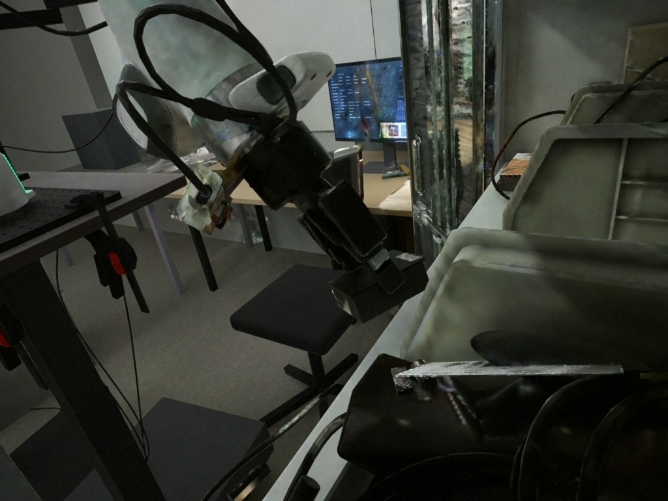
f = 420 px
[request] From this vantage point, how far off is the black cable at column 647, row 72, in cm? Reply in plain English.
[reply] Somewhere near 43.8 cm.
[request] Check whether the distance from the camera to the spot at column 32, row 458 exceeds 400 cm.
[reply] Nope
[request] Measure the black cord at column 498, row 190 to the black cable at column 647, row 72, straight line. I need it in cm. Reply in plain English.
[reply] Best guess: 27.0 cm.
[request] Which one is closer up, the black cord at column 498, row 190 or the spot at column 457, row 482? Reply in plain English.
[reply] The spot at column 457, row 482, I think.
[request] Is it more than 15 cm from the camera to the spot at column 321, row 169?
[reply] Yep
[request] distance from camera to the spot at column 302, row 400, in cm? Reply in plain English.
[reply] Approximately 167.1 cm.
